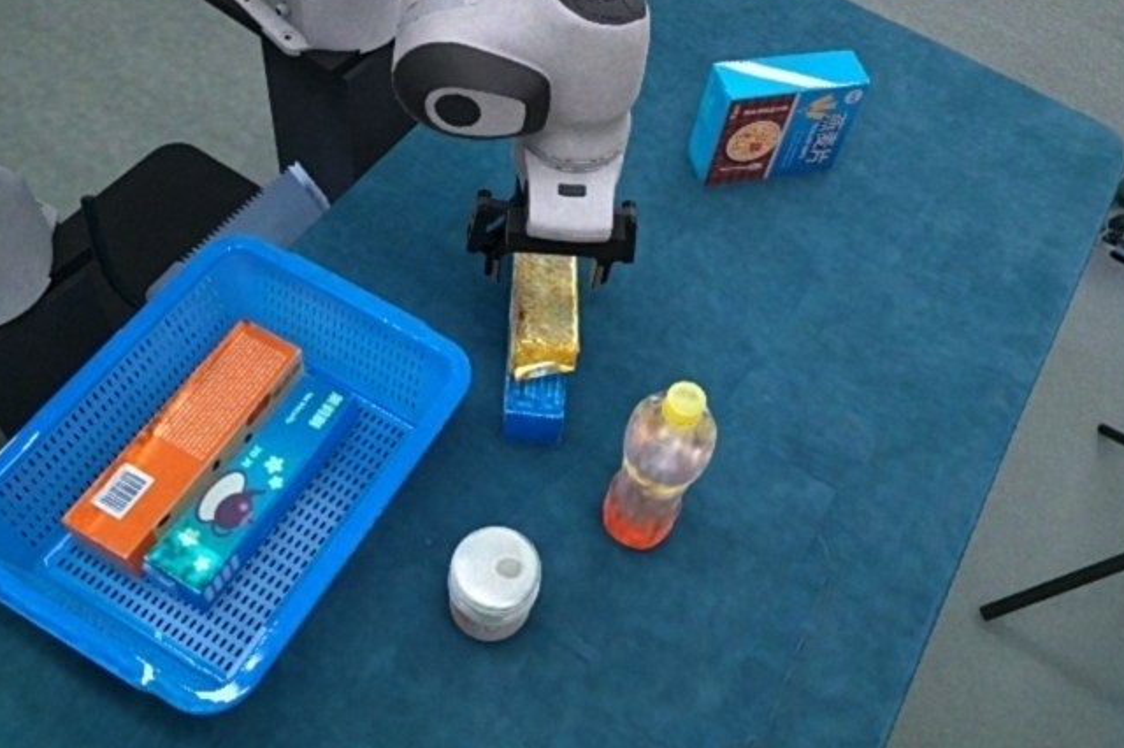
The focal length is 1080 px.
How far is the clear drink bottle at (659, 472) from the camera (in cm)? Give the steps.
Physical size ≈ 5.5 cm
Opposite edges: (623, 456), (688, 486)
Size in the image = sqrt((688 - 623)^2 + (486 - 456)^2) = 72 px
Depth = focal length * physical size / size in the image = 1080 * 5.5 / 72 = 82.5 cm
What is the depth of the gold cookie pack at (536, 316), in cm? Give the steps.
Physical size ≈ 6.2 cm
Opposite edges: (511, 316), (577, 318)
Size in the image = sqrt((577 - 511)^2 + (318 - 316)^2) = 66 px
Depth = focal length * physical size / size in the image = 1080 * 6.2 / 66 = 101.5 cm
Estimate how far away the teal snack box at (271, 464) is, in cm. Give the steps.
Physical size ≈ 21.6 cm
Opposite edges: (169, 593), (337, 383)
Size in the image = sqrt((337 - 169)^2 + (593 - 383)^2) = 269 px
Depth = focal length * physical size / size in the image = 1080 * 21.6 / 269 = 86.7 cm
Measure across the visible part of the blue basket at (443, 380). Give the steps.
Physical size ≈ 35.3 cm
Opposite edges: (66, 643), (334, 274)
Size in the image = sqrt((334 - 66)^2 + (643 - 274)^2) = 456 px
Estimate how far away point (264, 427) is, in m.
0.924
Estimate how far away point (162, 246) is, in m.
1.733
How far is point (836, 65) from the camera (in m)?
1.152
